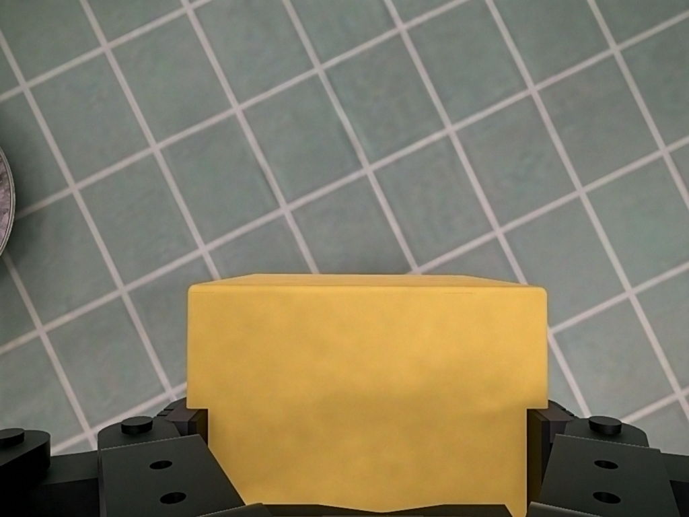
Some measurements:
depth to the spot at pixel (447, 475):
10 cm
Euclidean distance the spot at pixel (327, 339) to the spot at pixel (494, 496):
5 cm
distance from camera to the spot at pixel (385, 322):
10 cm
Euclidean distance the spot at pixel (19, 499) to the spot at pixel (385, 322):
7 cm
